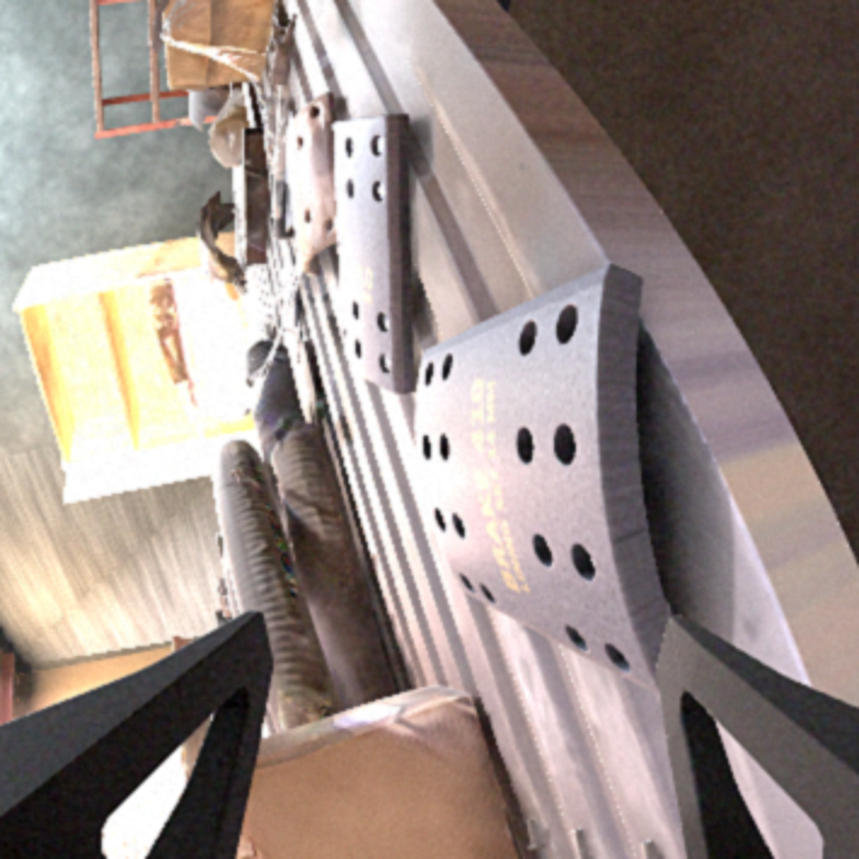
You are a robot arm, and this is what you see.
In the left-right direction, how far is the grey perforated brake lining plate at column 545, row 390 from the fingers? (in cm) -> 2.8 cm right
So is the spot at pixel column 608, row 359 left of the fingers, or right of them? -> right
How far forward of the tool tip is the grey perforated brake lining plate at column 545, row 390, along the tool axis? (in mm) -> 128 mm
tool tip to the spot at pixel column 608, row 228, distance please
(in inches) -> 7.0 in
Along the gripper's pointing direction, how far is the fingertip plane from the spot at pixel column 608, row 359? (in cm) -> 10.4 cm
